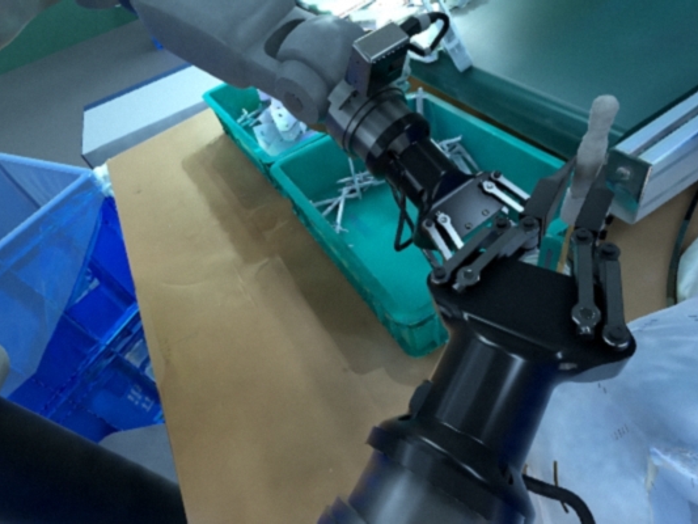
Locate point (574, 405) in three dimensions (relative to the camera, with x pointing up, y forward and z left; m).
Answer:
(-0.101, 0.296, -0.159)

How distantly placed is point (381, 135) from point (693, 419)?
0.29m

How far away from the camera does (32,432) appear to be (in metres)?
0.54

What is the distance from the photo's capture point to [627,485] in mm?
278

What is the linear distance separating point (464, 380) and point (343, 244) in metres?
0.30

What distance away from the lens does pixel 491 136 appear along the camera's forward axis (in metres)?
0.53

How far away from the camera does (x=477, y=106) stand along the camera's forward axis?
22.86 inches

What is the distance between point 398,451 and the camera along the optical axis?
0.15m

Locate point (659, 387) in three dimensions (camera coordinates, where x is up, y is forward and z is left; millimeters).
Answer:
(-79, 264, -195)

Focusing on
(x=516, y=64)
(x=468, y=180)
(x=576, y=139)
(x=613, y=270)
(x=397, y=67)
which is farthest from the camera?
(x=516, y=64)

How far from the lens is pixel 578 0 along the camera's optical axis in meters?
0.60

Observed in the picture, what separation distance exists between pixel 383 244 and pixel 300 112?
0.692 feet

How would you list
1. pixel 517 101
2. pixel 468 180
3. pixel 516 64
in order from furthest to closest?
pixel 516 64
pixel 517 101
pixel 468 180

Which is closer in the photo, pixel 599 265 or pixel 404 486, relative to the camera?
pixel 404 486

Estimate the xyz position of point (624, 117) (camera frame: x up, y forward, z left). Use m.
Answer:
(0.151, 0.435, -0.286)

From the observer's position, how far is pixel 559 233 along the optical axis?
41.9cm

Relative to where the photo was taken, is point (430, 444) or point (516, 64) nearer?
point (430, 444)

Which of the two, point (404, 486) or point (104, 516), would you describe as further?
point (104, 516)

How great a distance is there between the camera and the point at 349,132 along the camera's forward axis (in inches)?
14.62

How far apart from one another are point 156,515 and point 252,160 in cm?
64.4

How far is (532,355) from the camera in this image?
0.565ft

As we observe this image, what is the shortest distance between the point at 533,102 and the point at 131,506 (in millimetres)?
834

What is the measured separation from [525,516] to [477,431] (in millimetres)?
31
